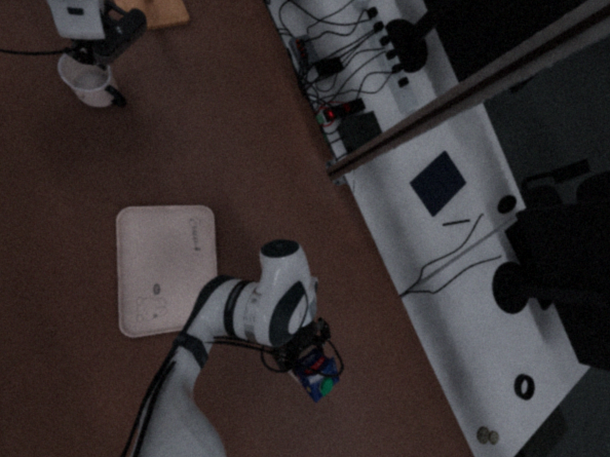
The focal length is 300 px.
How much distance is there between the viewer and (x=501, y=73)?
1.278 feet

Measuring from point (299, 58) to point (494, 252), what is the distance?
996 millimetres

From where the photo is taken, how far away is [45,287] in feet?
2.235

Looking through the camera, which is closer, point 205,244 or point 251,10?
point 205,244

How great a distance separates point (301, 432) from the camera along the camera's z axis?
2.776 feet

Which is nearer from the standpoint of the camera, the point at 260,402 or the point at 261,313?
the point at 261,313

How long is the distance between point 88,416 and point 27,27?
0.898 meters

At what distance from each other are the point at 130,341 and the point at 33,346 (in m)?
0.184

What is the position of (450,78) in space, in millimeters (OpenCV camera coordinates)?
(564, -582, 1147)

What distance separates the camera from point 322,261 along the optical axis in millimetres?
906

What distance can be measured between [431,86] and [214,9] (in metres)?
0.784

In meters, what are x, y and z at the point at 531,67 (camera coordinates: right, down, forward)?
(0.276, -0.197, 0.358)

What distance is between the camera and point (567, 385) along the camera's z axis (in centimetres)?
123.2

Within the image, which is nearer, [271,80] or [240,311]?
[240,311]

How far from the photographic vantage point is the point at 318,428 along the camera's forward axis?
34.00 inches

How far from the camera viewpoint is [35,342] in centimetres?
66.9

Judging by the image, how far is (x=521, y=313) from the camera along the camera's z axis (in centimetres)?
117.5
